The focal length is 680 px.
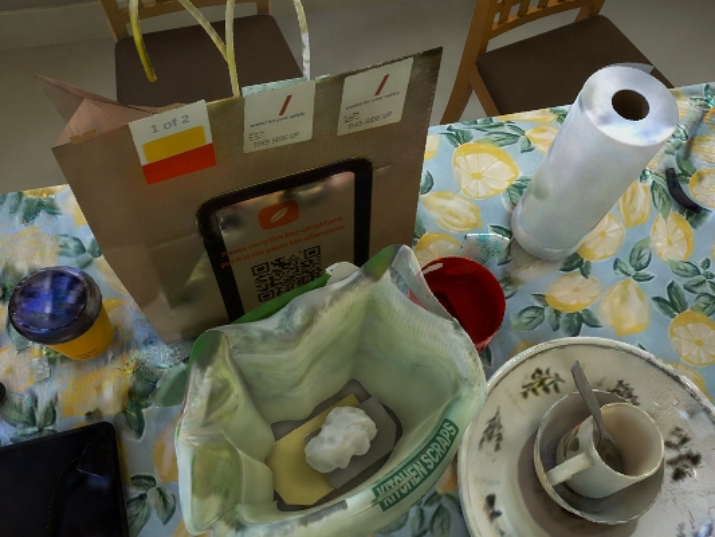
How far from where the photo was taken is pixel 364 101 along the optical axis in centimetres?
62.6

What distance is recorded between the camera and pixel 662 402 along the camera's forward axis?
0.83m

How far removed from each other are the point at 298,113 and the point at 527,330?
0.46 m

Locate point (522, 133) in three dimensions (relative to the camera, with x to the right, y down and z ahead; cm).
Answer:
(24.9, -20.3, 102.8)

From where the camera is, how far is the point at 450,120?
1.72 metres

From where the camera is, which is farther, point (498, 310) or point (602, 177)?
point (498, 310)

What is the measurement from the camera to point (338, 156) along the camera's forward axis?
2.230 ft

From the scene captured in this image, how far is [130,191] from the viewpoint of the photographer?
0.61m

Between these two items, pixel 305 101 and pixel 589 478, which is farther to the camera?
pixel 589 478

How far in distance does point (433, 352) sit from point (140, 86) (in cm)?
94.9

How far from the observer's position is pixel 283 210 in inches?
28.29

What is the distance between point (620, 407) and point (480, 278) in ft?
0.76

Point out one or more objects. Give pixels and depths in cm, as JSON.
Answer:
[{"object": "compost bin", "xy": [408, 333], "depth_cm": 67.2}, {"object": "brown paper bag", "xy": [263, 216], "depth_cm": 71.5}]

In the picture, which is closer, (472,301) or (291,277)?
(291,277)

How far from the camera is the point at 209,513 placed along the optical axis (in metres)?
0.57

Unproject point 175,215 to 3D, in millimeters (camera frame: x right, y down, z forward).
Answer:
(-175, -51, 658)

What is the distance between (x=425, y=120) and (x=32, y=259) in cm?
54.9

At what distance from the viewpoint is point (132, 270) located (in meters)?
0.70
